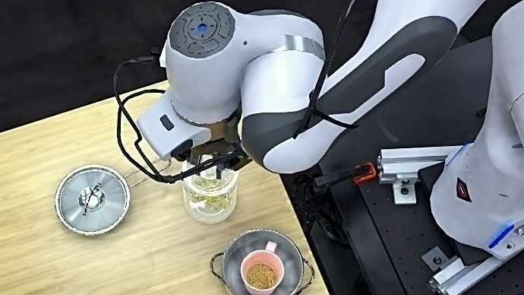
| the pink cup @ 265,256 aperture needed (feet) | 0.2 |
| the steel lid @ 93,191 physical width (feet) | 0.4 |
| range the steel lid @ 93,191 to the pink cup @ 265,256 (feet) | 1.0 |
